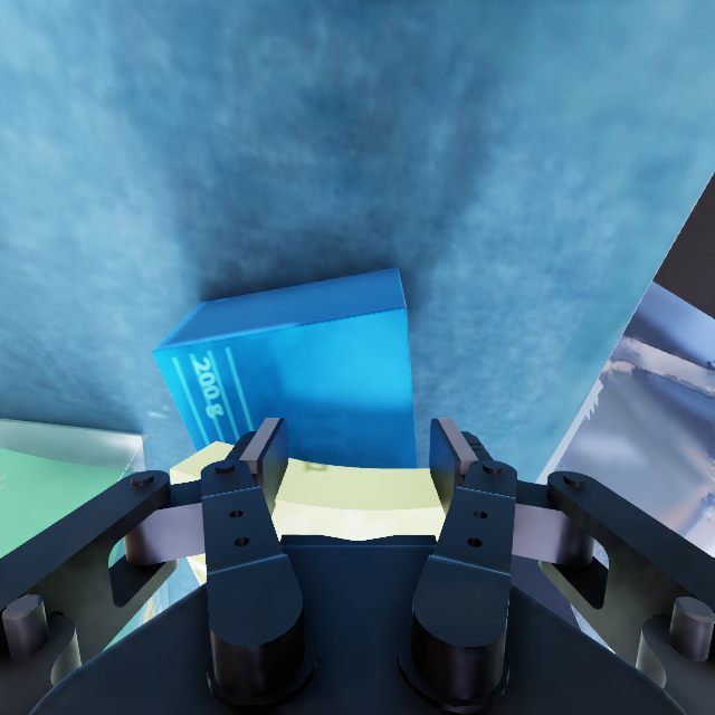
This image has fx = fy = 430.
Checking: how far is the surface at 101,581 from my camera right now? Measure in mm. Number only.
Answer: 84
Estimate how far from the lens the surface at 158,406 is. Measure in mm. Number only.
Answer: 225
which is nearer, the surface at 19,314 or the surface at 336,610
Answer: surface at 336,610
